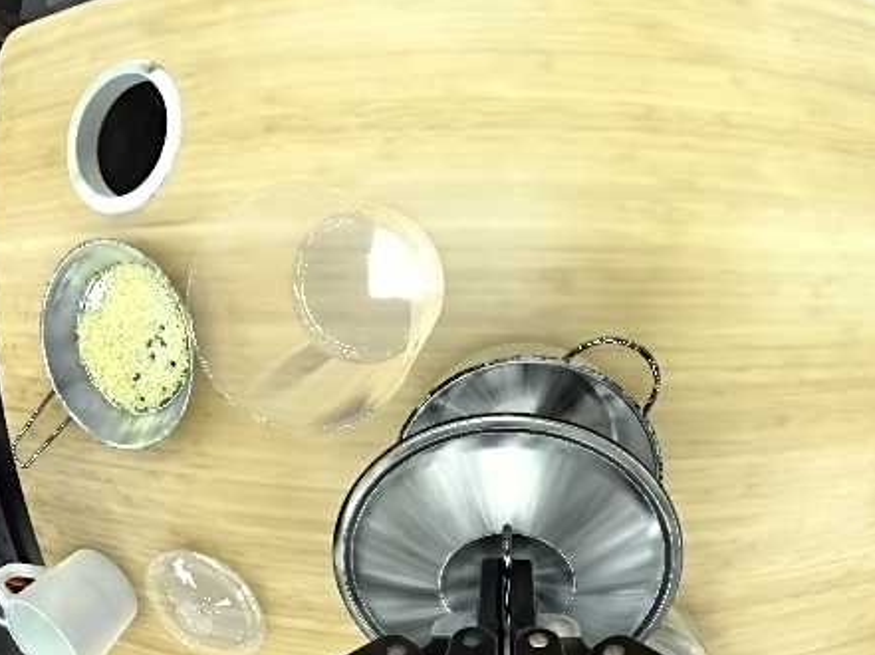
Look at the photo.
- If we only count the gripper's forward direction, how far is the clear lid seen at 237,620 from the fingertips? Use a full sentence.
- The along-axis distance from the fingertips to the clear lid seen at 237,620 works out to 4.4 in.
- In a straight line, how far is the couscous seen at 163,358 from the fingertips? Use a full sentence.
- The Euclidean distance from the gripper fingertips to the couscous seen at 163,358 is 9.1 in.
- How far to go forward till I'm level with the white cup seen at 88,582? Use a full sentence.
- The forward distance from the fingertips along the tool axis to the white cup seen at 88,582 is 3.2 in.
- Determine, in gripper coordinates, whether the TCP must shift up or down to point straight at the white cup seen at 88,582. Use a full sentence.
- In gripper coordinates, pointing straight at the white cup seen at 88,582 requires the gripper to move down.
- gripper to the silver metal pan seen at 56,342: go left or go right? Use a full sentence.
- To reach the silver metal pan seen at 56,342, the hand has to go left.
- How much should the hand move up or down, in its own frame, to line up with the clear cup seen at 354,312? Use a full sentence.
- The gripper's vertical error to the clear cup seen at 354,312, expressed in its own frame, is 2.9 in up.
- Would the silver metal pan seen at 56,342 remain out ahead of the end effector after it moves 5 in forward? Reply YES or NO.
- NO.
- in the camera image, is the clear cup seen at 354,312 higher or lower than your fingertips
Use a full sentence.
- The clear cup seen at 354,312 is higher in the camera image.
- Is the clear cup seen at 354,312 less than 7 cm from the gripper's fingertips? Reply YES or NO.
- NO.
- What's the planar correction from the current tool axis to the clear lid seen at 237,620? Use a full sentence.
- To center the clear lid seen at 237,620 on the tool axis, the gripper moves 7.1 in to the left and 5.2 in down.
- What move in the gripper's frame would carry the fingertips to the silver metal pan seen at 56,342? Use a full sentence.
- The TCP reaches the silver metal pan seen at 56,342 after a tool-frame translation of 10.9 in to the left, 2.2 in up and 3.9 in forward.
